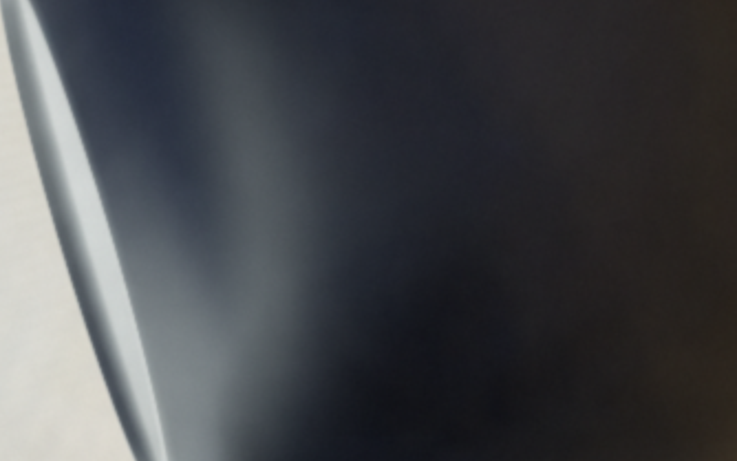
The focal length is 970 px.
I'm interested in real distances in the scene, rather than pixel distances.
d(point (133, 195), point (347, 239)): 1.0 inches
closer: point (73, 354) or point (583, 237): point (583, 237)
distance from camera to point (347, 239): 3.6 inches
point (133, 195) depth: 4.1 inches
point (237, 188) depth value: 3.7 inches
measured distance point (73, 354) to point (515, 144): 13.1 inches
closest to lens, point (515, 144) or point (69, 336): point (515, 144)
